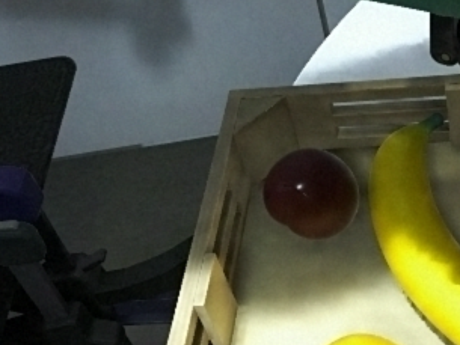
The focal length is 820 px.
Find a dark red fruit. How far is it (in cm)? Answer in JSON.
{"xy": [322, 201], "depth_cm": 44.4}
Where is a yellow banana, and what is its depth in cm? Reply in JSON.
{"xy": [435, 253], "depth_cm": 41.3}
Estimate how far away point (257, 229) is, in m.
0.490
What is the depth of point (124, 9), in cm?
142.8
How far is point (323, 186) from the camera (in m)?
0.446
